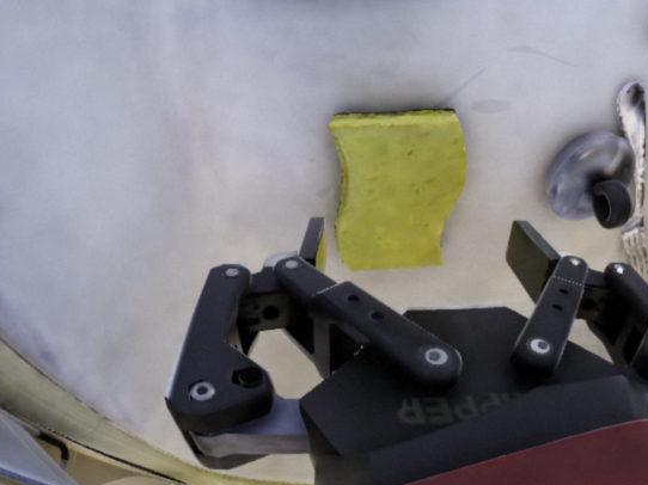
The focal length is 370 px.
Grasp planning: width of the yellow green sponge near (402,178) (centimetres)?

approx. 7.2cm

camera to the yellow green sponge near (402,178) distance pls
Measure in centimetres.

approx. 20.7cm

